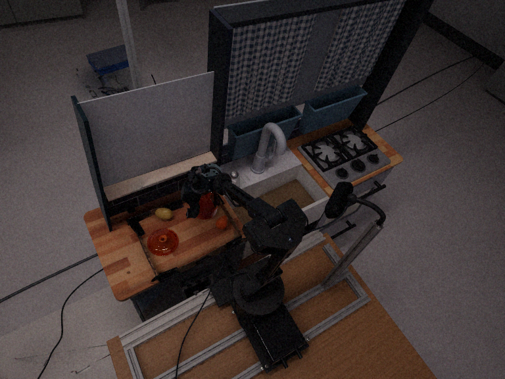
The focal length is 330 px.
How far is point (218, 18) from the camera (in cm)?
66.1
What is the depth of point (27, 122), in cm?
180.4
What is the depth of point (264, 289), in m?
0.764
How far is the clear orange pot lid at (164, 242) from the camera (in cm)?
89.4
